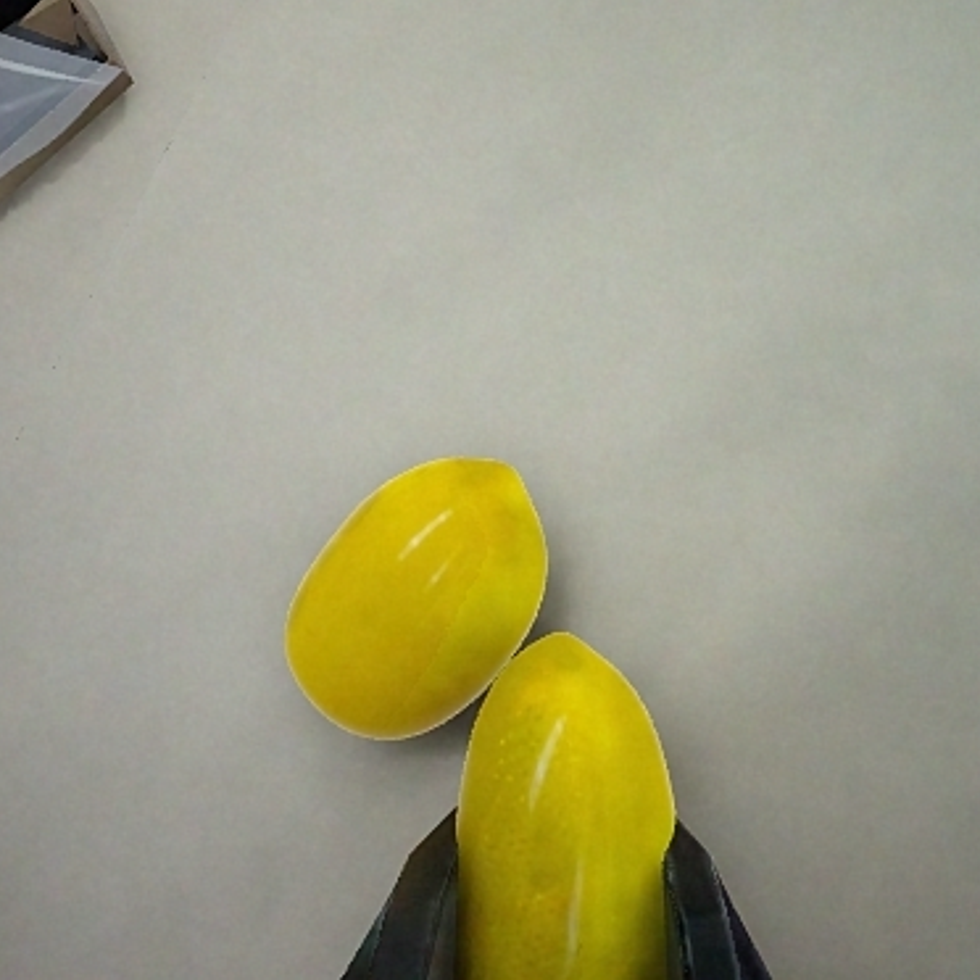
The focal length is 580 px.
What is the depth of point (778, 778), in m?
0.140
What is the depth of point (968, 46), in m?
0.206
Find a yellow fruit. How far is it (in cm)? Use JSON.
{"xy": [588, 860], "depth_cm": 8.7}
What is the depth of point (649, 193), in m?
0.208
